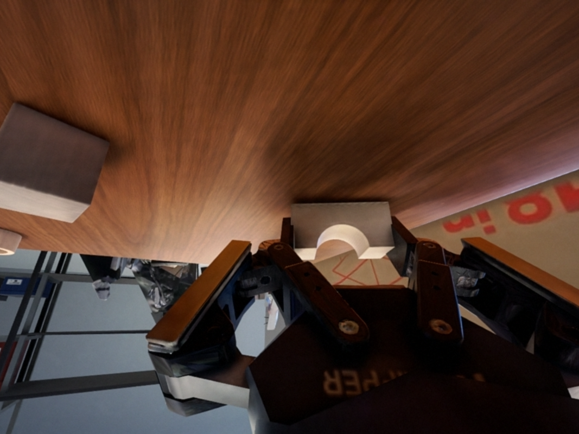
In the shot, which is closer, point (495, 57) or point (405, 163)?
point (495, 57)

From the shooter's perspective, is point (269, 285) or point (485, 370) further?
point (269, 285)

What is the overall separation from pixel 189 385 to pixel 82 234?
8.48 inches

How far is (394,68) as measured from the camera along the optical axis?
0.075 metres

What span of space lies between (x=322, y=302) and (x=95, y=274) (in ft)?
4.142

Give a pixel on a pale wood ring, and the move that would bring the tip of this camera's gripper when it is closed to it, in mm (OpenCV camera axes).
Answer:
(7, 240), offset (-267, 12, 38)

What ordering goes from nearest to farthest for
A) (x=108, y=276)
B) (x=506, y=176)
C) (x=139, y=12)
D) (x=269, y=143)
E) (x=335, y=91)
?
1. (x=139, y=12)
2. (x=335, y=91)
3. (x=269, y=143)
4. (x=506, y=176)
5. (x=108, y=276)

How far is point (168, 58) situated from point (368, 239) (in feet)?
0.406

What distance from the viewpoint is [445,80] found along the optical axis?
79 mm

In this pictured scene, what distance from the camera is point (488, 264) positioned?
10.3cm

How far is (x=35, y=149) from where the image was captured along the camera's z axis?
0.085 metres

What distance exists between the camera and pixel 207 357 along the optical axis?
0.070 metres

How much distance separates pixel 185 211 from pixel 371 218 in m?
0.126

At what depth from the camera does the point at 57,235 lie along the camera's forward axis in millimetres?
221

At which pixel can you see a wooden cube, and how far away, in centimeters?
(12, 178), 7.9 centimeters

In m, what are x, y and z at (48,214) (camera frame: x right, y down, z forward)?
(-0.099, -0.001, 0.101)

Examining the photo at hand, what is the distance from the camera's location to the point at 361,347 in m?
0.066

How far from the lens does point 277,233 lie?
21.8cm

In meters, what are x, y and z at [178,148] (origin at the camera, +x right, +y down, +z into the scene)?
(-0.049, -0.030, 0.109)
